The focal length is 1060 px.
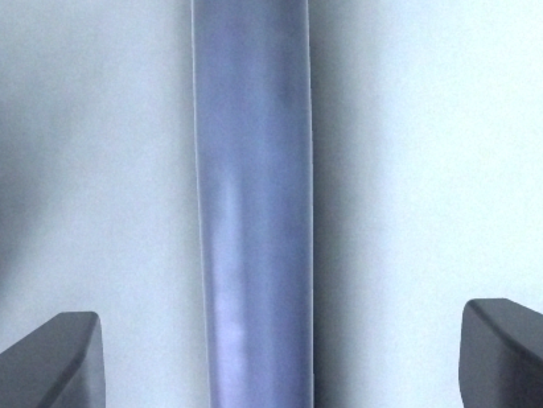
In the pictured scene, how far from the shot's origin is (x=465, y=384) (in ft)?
0.354

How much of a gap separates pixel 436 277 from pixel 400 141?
0.022 metres

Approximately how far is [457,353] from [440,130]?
1.35 inches

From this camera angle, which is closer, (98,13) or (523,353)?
(523,353)

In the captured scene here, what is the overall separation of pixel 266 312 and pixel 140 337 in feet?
0.075

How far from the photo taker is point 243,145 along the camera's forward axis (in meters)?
0.144

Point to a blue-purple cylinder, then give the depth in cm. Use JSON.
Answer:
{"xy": [231, 32], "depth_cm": 14.5}

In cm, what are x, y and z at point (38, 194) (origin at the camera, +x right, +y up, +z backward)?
(-3.4, 0.1, -15.5)

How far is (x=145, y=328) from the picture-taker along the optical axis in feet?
0.511

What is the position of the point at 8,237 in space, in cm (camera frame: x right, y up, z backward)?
(-3.9, -0.5, -15.4)

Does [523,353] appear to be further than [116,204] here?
No

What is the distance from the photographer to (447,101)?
166 mm

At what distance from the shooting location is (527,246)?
0.544 feet

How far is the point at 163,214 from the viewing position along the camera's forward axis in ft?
0.517

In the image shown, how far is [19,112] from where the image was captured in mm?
155

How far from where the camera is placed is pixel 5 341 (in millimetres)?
152

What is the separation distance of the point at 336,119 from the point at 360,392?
4.2cm
